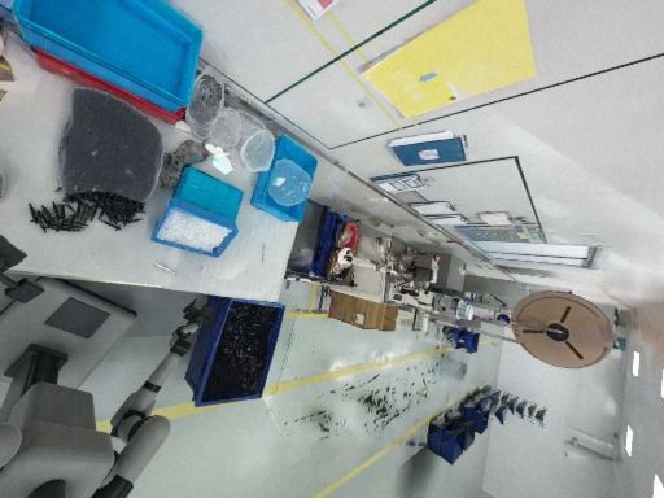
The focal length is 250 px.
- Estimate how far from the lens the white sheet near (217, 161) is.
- about 106cm
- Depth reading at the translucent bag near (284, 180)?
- about 121cm
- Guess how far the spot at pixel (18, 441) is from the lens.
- about 48cm
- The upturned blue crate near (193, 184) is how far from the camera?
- about 94cm
